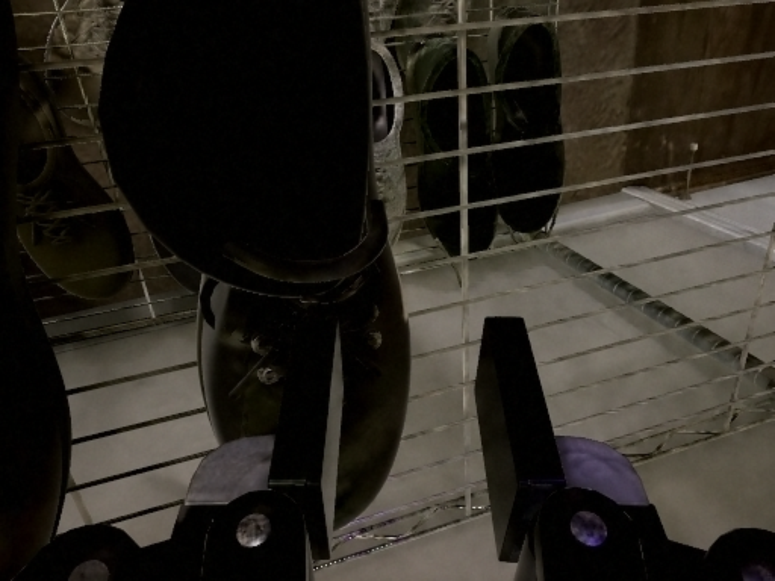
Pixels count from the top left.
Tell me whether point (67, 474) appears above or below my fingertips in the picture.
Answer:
Point (67, 474) appears below the fingertips in the picture.
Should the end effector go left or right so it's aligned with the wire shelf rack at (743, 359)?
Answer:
Right, that's it.
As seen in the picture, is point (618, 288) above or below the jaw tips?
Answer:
In the picture, point (618, 288) is above the jaw tips.
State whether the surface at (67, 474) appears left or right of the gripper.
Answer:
Left, I think.
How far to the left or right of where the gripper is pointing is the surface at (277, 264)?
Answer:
From here, 37 mm left.
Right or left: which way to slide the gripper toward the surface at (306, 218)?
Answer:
Should be left.
